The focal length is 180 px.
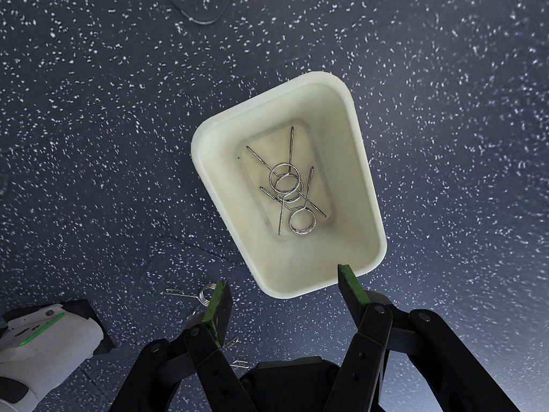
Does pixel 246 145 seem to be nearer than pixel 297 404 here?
No

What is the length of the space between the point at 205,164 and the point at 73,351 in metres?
0.579

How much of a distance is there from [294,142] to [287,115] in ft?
0.202

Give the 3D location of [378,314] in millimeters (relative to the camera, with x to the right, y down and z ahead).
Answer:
(54, 56, 94)

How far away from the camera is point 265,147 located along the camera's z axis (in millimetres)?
357

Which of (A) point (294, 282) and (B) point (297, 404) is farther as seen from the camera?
(A) point (294, 282)

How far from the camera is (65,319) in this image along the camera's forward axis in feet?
1.445

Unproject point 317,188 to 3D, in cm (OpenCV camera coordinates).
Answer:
(8.9, -3.7, 38.3)

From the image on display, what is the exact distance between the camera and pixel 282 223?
0.407 meters

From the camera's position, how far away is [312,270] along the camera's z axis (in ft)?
1.013

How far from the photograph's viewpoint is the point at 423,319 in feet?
0.286

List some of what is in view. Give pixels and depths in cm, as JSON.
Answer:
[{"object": "silver spring clip", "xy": [302, 232], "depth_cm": 39.7}]

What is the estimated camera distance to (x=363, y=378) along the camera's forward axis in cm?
6.7

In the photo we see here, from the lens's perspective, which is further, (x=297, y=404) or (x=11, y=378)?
(x=11, y=378)

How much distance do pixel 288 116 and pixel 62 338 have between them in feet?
2.275

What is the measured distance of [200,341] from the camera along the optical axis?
3.68 inches

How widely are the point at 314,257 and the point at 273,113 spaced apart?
0.812ft

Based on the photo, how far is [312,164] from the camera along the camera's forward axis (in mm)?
368
